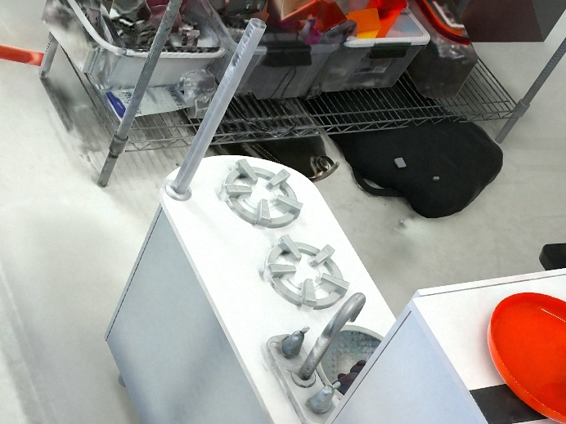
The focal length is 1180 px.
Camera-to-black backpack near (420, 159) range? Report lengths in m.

2.83 m.

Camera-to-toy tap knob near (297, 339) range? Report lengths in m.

1.69 m.

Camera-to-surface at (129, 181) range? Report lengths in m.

2.53 m.

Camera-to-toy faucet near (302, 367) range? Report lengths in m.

1.68 m.

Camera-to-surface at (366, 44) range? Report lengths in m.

2.68 m.

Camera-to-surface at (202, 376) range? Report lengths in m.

1.82 m.

